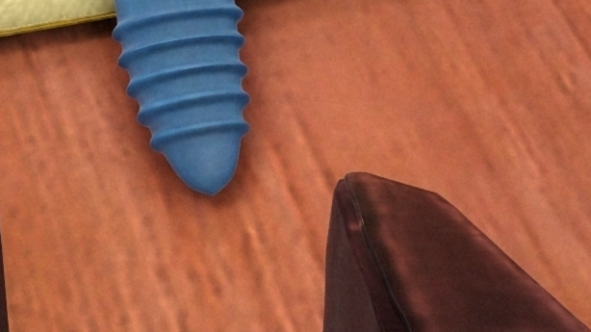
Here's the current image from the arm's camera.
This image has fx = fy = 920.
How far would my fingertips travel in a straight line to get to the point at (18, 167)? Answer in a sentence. The distance from the fingertips to the point at (18, 167) is 2.9 inches.
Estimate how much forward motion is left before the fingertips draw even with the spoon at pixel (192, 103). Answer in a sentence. Moving straight along its axis, the tool tip reaches the level of the spoon at pixel (192, 103) after 2.2 inches.
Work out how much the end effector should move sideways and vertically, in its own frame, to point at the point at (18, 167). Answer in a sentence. To line the gripper up with the point at (18, 167) in its own frame, it should move 1.2 inches to the left and 0.6 inches down.
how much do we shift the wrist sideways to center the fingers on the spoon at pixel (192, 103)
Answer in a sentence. The lateral shift required before the jaws line up with the spoon at pixel (192, 103) is 0.1 inches to the right.
